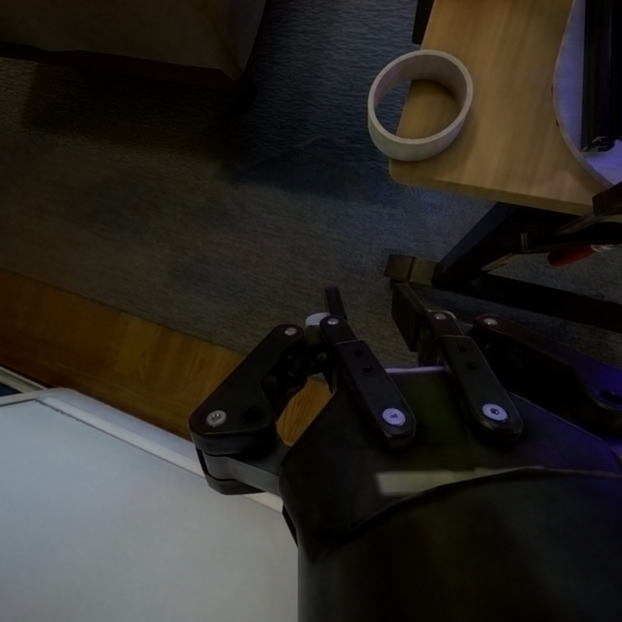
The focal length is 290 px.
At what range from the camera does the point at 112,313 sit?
122.1 centimetres

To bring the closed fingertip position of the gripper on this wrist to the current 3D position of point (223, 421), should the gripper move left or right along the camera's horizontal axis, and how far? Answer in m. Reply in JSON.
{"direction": "left", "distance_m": 0.055}

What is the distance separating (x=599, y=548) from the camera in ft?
0.106

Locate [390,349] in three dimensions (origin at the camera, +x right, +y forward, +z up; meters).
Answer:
(0.268, 0.991, -0.130)

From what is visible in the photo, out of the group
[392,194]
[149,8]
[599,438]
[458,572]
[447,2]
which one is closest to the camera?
[458,572]

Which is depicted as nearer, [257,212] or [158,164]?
[257,212]

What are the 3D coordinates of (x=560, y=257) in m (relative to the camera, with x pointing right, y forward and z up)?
(0.316, 0.371, 0.067)

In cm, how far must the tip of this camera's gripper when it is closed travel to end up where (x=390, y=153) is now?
17.8

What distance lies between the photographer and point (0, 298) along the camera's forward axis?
1341 mm

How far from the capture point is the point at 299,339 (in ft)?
0.381

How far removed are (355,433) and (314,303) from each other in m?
0.978

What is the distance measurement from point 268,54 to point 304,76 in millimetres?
187

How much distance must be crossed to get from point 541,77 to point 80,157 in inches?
66.48

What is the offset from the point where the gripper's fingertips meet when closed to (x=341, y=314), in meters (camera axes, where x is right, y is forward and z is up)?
(-0.018, -0.036, -0.007)

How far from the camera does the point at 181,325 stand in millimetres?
1148

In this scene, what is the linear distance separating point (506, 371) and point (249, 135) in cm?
130.0

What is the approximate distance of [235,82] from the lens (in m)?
0.899

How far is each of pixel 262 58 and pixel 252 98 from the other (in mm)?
175

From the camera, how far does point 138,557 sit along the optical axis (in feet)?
2.054

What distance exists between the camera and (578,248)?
1.124 ft

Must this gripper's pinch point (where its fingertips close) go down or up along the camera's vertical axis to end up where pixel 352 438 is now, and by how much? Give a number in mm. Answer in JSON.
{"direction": "down", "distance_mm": 38}

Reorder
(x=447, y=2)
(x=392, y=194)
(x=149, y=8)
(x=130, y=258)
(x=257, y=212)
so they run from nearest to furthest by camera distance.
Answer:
1. (x=447, y=2)
2. (x=149, y=8)
3. (x=392, y=194)
4. (x=257, y=212)
5. (x=130, y=258)

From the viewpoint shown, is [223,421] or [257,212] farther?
[257,212]

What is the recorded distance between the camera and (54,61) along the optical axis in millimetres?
1072

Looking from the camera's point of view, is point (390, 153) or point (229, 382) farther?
point (390, 153)

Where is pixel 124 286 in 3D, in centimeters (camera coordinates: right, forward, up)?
(-77.0, 121.2, 10.2)

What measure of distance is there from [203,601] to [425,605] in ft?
2.626
